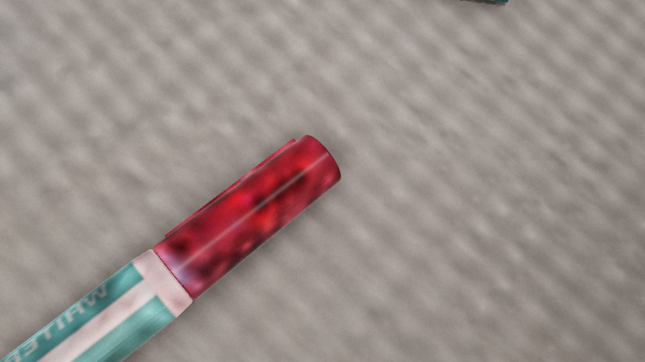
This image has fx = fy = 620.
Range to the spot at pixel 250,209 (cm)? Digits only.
14.1
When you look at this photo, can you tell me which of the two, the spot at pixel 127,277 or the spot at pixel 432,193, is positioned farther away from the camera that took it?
spot at pixel 432,193
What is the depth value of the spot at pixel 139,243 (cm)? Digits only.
15.2
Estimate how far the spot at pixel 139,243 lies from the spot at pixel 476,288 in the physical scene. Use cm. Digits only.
8.5
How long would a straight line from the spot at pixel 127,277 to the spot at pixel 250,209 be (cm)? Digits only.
3.0
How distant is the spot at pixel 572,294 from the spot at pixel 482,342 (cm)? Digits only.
2.8
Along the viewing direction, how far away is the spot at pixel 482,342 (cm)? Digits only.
15.4
